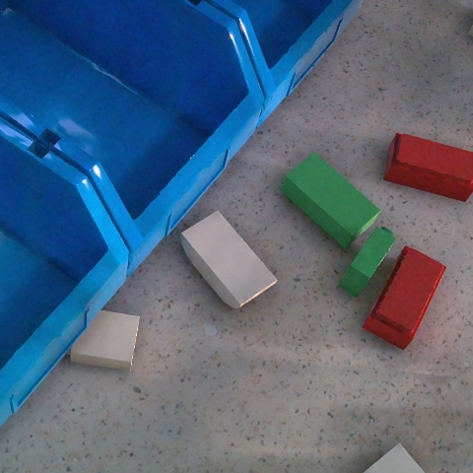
What would the block at (231, 260) measure tip to tip? Reply in plain English.
It's about 6.5 centimetres long.

Compute the real length of the long green toy brick at (325, 208). Reply in plain English.
It comes to about 6.6 centimetres.

The red toy brick at (431, 165) is how far from the camera? Reply in plain English.
Approximately 64.8 centimetres.

The long green toy brick at (325, 208) width? Reply in plain English.
3.7 centimetres

I'm wondering whether the block at (231, 260) is less wide than 2 centimetres.
No

